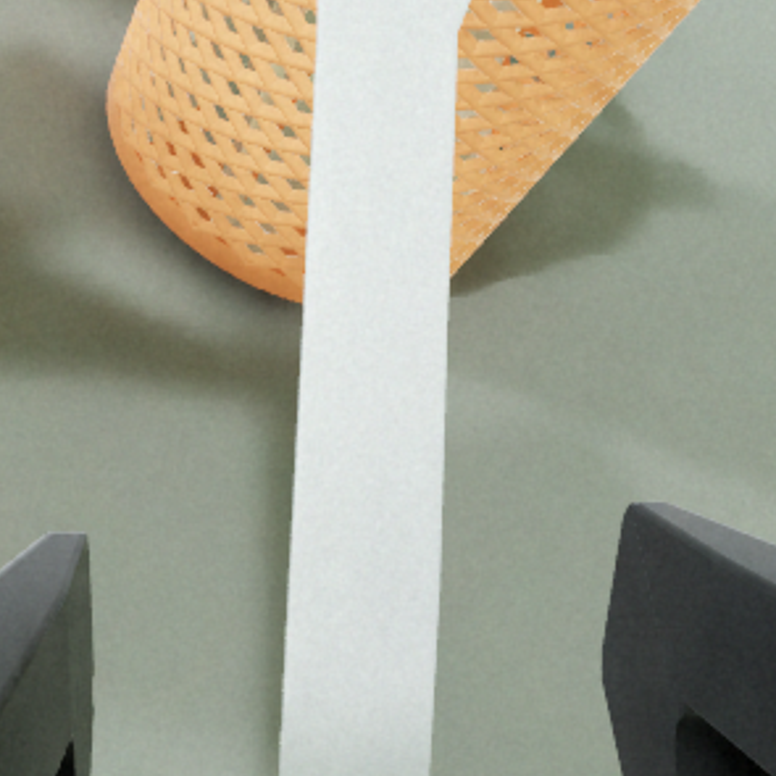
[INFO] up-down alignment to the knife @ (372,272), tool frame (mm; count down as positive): -21
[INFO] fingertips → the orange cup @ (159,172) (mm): 180
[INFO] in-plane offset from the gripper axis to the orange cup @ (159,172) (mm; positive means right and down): (-17, 31)
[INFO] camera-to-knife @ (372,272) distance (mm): 96
